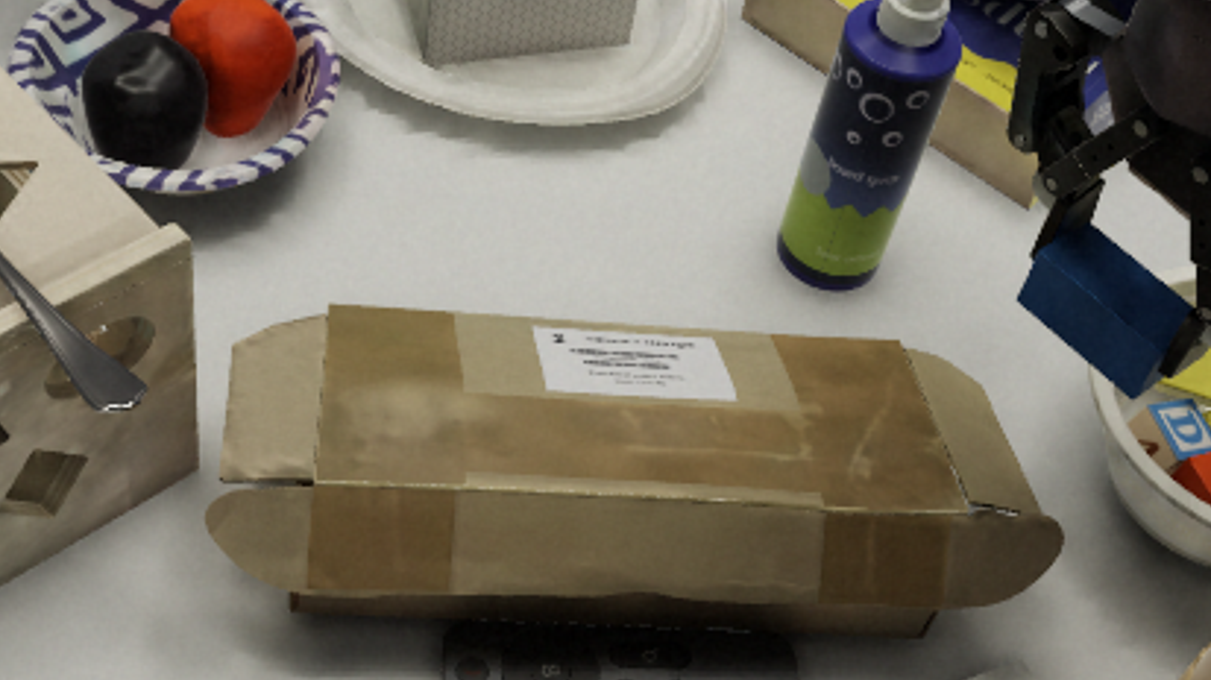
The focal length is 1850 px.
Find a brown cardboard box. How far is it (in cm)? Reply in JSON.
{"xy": [385, 458], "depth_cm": 68.4}
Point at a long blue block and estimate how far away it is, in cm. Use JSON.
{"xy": [1098, 323], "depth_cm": 67.0}
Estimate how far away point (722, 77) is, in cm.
95.3
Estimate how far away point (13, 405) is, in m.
0.645
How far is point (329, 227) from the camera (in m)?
0.853
